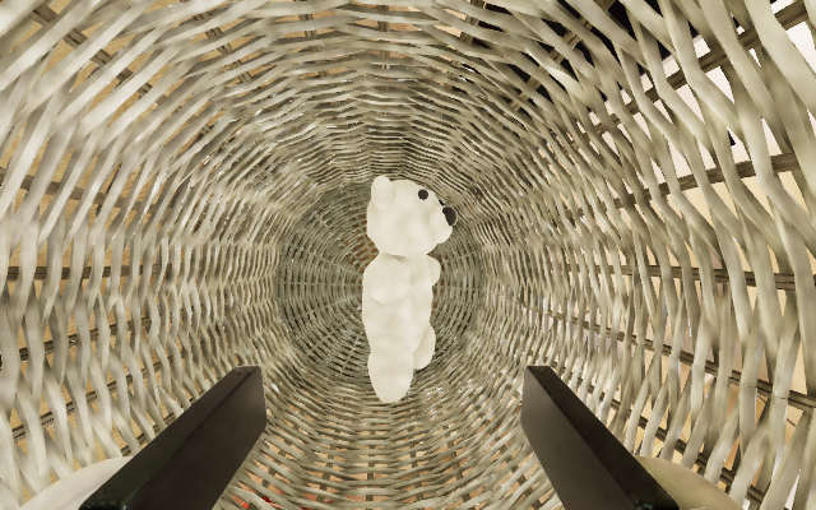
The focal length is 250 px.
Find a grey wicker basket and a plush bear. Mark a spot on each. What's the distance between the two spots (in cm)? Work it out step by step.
Grey wicker basket: pixel (511, 246), depth ~ 17.0 cm
Plush bear: pixel (406, 334), depth ~ 14.9 cm
Difference in the image plane ~ 9.1 cm
Depth difference = 17.0 - 14.9 = 2.1 cm
Straight-line distance = sqrt(difference in the image plane**2 + depth difference**2) = sqrt(9.1**2 + 2.1**2) = 9.3 cm
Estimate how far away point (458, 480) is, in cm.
13.8
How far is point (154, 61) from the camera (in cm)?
7.4
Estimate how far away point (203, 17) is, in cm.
7.2
